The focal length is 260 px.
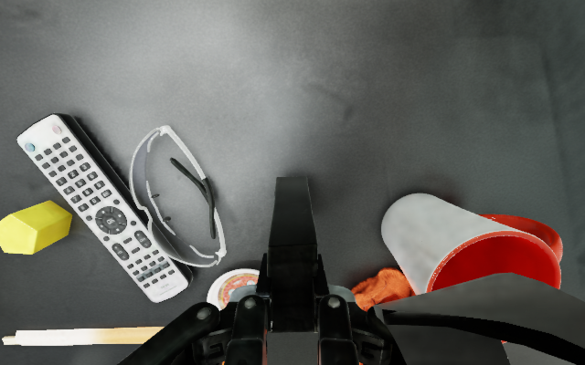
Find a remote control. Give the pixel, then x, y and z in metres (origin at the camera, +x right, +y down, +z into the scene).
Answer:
[107,196], at (-0.174, 0.013, 0.241)

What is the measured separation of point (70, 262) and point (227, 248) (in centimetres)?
17.3

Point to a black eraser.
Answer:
[292, 261]

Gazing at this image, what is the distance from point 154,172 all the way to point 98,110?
2.92 inches

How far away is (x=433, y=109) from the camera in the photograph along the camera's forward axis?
0.813ft

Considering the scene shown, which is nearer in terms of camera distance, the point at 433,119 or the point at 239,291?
the point at 239,291

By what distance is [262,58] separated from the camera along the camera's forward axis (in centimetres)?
23.4

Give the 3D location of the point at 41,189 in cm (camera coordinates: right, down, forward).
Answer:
(-25.5, 0.7, 26.1)

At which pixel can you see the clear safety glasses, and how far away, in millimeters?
(189,252), 272 millimeters

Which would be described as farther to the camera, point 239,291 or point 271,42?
point 271,42

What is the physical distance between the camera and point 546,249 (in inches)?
6.43

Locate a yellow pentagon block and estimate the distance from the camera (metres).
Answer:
(39, 230), 0.232 metres

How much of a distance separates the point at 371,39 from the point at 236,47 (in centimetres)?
12.2

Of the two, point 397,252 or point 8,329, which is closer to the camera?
point 397,252

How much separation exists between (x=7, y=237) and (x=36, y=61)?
0.161m

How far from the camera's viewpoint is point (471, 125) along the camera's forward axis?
252 millimetres

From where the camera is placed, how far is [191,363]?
105 millimetres

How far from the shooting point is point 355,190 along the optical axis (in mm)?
267

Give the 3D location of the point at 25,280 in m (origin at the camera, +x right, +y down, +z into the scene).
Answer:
(-0.299, 0.110, 0.287)

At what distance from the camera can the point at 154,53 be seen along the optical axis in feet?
0.758

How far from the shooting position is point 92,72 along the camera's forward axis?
234 millimetres
